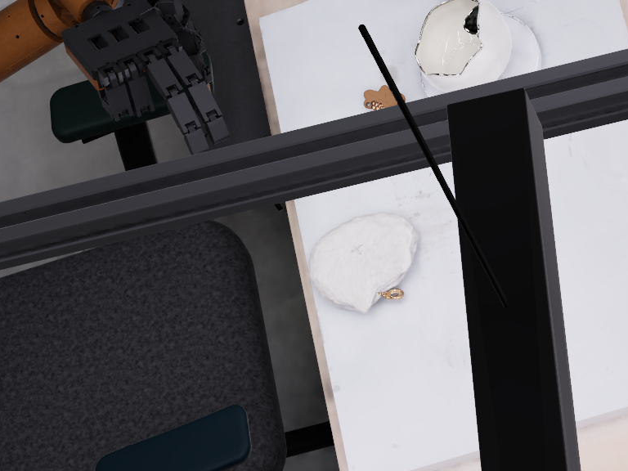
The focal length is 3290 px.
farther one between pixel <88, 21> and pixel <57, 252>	Pixel <88, 21>
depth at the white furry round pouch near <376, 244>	14.5 feet
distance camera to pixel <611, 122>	8.4 feet
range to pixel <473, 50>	14.9 feet
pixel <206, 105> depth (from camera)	14.1 feet
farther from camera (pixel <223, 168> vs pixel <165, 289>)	Pixel <165, 289>
